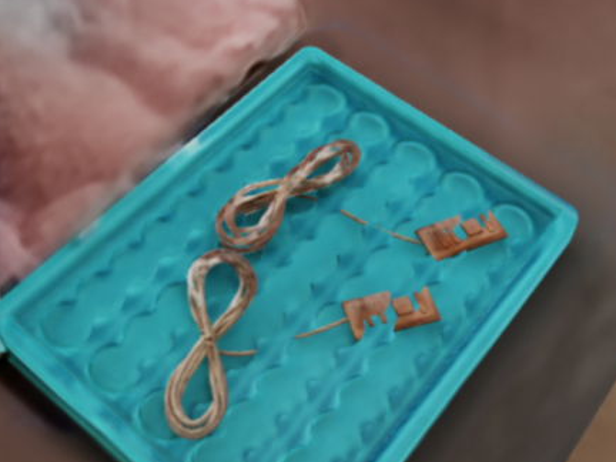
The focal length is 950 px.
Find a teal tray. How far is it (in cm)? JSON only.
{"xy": [372, 401], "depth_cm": 22.2}
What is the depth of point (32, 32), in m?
0.275
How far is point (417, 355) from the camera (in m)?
0.230
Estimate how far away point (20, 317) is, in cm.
22.2
